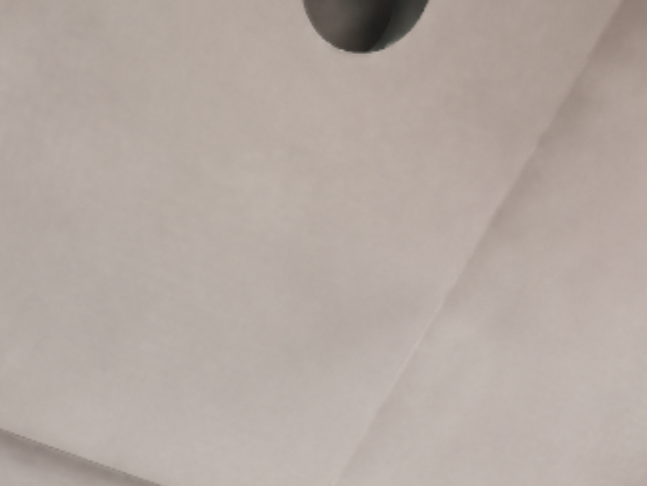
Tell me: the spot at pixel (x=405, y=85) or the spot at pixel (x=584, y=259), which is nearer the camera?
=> Closer: the spot at pixel (x=405, y=85)
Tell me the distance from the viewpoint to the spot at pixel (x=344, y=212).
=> 86 mm or so.
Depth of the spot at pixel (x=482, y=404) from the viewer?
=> The spot at pixel (x=482, y=404) sits about 115 mm away.
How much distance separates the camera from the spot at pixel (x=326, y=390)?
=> 91 mm or so.
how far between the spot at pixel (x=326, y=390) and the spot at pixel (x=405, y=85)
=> I get 46 mm.
